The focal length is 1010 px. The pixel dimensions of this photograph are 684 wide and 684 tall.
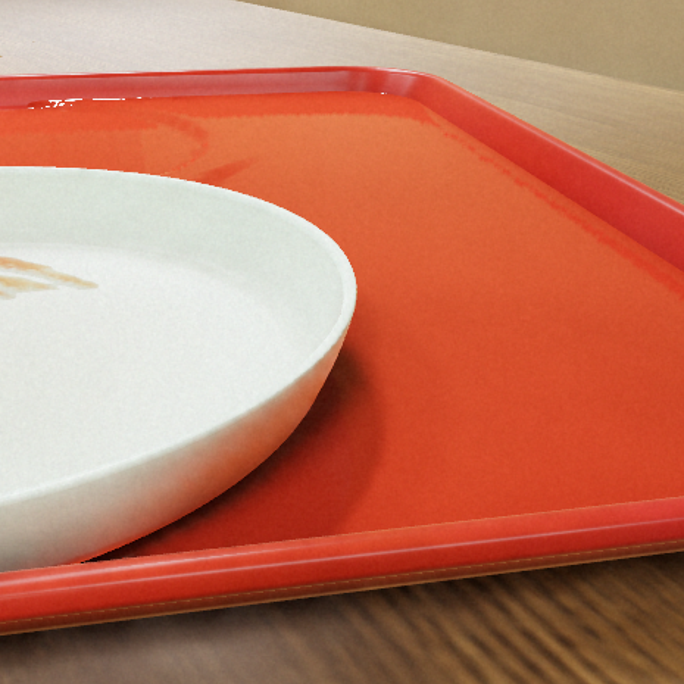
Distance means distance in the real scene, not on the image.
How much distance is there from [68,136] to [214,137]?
0.064 m

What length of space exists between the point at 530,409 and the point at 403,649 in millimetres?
70

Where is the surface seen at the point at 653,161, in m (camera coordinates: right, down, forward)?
(0.127, -0.074, 0.418)

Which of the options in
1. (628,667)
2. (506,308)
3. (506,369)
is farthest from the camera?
(506,308)

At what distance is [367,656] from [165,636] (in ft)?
0.098

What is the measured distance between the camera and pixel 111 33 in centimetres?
75.4

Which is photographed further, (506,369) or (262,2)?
(262,2)

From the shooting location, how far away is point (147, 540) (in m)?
0.162

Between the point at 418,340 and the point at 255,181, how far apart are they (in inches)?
5.78

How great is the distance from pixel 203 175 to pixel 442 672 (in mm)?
253

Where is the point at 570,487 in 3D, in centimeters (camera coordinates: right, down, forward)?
(3.9, 2.5, 17.6)

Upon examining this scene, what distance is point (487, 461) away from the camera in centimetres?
18.3

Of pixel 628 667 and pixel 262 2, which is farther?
pixel 262 2

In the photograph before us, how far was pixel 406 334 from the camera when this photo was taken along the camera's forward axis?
0.235 meters

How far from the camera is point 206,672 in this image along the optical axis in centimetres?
14.0

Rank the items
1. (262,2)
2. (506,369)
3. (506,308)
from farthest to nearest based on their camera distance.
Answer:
(262,2)
(506,308)
(506,369)

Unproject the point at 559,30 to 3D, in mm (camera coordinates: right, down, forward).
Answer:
(134, -193, 633)

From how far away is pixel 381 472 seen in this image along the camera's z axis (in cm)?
17.9

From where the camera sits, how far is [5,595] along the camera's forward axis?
4.95 inches

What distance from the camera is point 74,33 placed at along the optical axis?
29.58 inches

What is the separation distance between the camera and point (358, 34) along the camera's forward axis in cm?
76.3

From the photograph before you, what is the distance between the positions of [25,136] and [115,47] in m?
0.285

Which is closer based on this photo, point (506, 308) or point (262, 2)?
point (506, 308)
